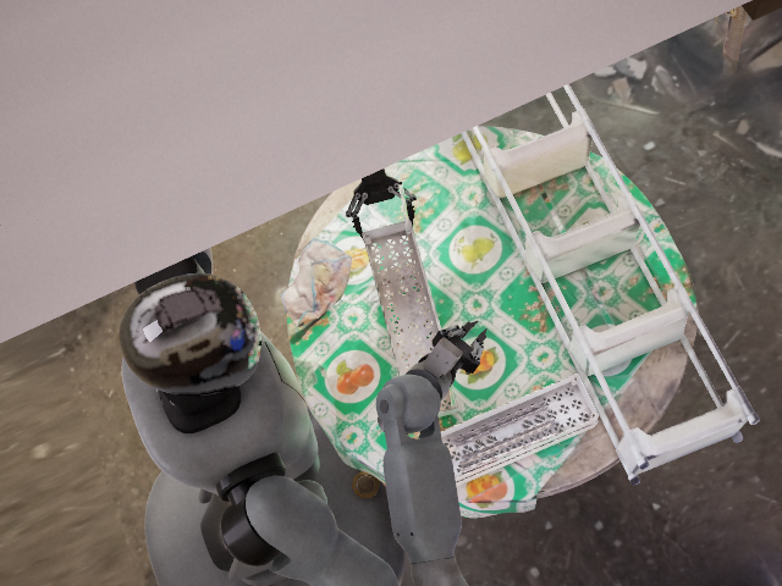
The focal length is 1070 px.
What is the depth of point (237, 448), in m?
1.51
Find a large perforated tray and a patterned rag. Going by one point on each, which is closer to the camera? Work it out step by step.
Large perforated tray: pixel (405, 302), depth ≈ 208.5 cm
Patterned rag: pixel (307, 302), depth ≈ 231.2 cm
Depths: 208.5 < 231.2
Answer: large perforated tray
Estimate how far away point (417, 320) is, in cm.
206.8
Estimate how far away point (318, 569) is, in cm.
152.5
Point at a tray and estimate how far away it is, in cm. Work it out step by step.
Pixel: (477, 423)
Edges: (507, 402), (528, 450)
Size in the image = √((528 − 507)² + (450 − 402)²) = 52 px
Physical size ≈ 10.3 cm
Depth = focal length × physical size ÷ size in the image = 1070 × 10.3 ÷ 52 = 211.9 cm
